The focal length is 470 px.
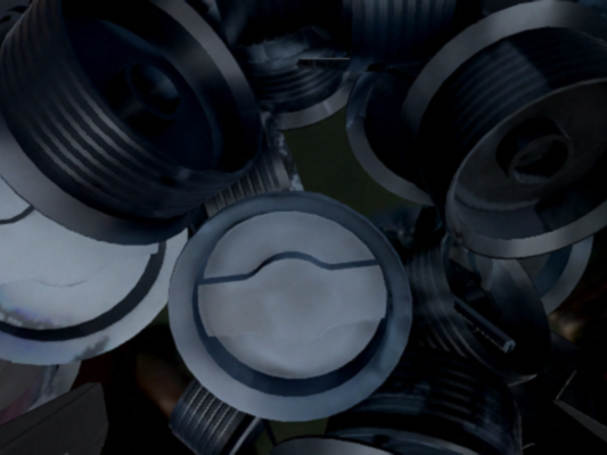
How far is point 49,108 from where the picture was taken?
10.8 cm

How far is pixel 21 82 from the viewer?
0.362ft

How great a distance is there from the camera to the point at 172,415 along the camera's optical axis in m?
0.224

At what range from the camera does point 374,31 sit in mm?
133

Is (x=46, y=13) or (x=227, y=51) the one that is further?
(x=227, y=51)

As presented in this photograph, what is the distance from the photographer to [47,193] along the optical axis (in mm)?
119

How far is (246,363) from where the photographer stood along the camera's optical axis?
0.166 metres

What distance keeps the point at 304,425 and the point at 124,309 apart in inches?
6.04

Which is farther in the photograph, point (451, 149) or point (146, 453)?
point (146, 453)

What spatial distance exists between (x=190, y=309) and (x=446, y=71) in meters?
0.108

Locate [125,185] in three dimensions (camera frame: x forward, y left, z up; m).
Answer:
(0.117, 0.044, 0.010)

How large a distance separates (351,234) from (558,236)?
2.73 inches

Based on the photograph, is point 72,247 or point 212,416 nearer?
point 72,247

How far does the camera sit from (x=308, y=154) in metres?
0.262

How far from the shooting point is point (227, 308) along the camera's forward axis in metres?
0.157

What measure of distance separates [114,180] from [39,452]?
0.060 metres

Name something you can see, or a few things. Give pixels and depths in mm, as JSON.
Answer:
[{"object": "round cap", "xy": [146, 94], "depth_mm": 144}]

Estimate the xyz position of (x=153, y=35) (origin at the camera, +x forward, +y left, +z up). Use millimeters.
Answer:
(151, 48, 61)
